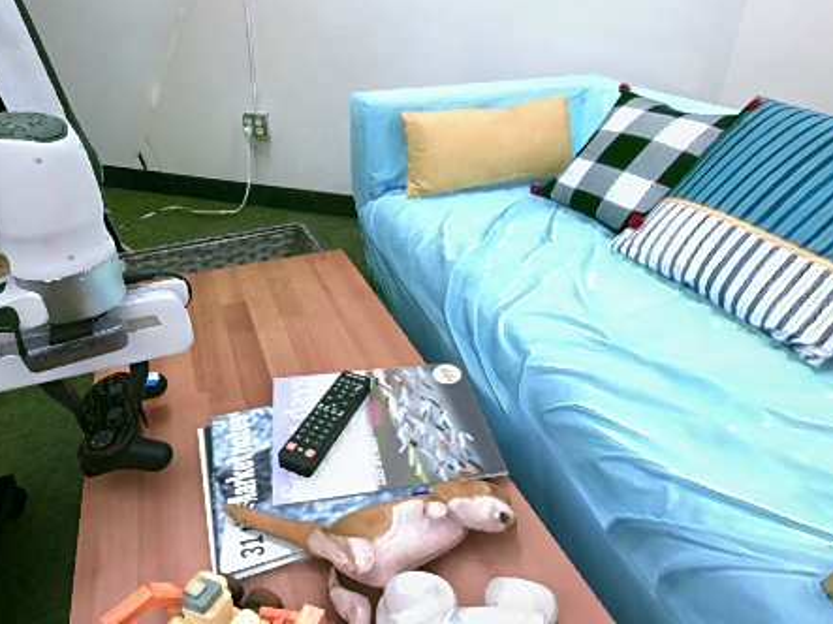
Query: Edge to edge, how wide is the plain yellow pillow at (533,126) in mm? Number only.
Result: 199
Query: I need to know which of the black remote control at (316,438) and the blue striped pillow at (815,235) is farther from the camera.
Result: blue striped pillow
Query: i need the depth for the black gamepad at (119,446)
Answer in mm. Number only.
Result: 575
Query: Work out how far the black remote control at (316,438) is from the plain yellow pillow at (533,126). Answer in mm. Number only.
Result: 1149
